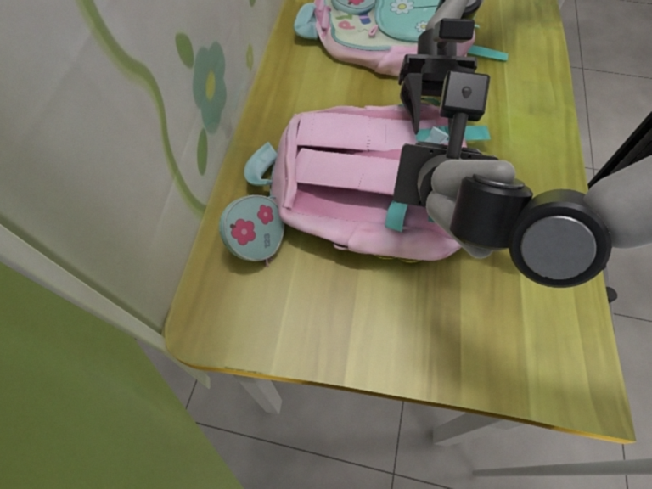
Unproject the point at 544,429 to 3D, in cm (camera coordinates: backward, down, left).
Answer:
(-115.9, 51.6, -60.8)

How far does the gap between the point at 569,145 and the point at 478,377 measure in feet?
1.42

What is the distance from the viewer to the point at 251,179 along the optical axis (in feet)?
2.05

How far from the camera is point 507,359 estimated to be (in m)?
0.52

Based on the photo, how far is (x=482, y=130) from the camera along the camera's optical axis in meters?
0.67

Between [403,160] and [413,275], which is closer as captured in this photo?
[403,160]

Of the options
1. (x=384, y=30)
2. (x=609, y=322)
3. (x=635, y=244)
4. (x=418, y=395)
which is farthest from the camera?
(x=384, y=30)

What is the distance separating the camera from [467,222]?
13.60 inches

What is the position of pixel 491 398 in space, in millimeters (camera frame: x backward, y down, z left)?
(-497, 184, -197)

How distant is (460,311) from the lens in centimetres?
55.1

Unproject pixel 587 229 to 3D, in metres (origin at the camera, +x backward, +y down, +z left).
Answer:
(-0.278, -0.010, -0.175)

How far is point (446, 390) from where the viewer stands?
0.50m

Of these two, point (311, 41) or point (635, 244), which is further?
point (311, 41)

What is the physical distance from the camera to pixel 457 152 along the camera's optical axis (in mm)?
416

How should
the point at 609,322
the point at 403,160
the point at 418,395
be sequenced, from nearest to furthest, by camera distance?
1. the point at 403,160
2. the point at 418,395
3. the point at 609,322

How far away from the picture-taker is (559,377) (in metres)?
0.51

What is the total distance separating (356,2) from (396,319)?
616 millimetres

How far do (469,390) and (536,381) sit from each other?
84 mm

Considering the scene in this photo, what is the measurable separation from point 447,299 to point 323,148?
0.945ft

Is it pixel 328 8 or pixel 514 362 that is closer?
pixel 514 362

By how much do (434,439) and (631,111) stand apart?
160.9 centimetres

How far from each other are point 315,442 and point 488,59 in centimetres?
102.2

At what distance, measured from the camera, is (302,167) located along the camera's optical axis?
1.957 feet
